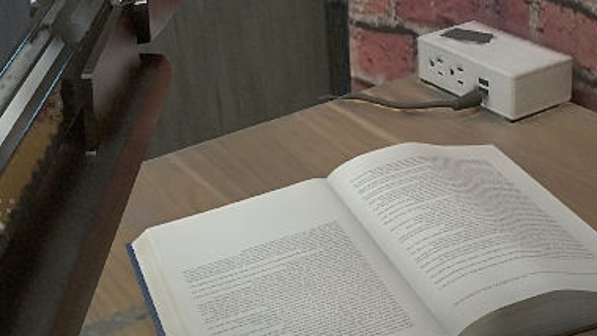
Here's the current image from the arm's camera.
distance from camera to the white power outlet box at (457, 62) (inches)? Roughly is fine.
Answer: 40 in
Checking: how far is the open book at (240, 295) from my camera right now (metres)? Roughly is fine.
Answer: 0.73 m
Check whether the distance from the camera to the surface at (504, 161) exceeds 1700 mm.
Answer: nope
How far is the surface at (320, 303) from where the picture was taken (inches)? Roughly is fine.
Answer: 28 in
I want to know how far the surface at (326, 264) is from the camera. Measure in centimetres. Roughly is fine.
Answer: 75 cm
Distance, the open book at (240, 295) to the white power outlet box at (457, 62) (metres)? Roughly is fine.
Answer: 0.38 m
